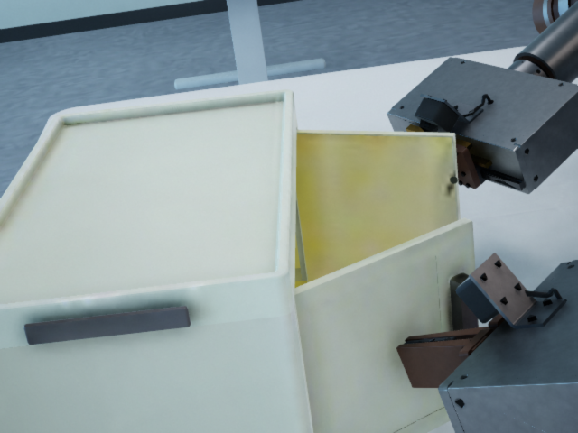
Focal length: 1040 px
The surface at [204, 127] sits 77.5 centimetres from the camera.
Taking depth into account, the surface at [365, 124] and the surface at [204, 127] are 51.0 centimetres apart.
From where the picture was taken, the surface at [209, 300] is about 53.7 centimetres away.
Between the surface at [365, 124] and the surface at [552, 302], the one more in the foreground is the surface at [552, 302].
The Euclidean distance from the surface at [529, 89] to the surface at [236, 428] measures 39.5 centimetres.
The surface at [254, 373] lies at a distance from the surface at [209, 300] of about 5.0 centimetres.
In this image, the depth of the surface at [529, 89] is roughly 81.9 centimetres.
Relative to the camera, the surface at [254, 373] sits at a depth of 55.6 centimetres.
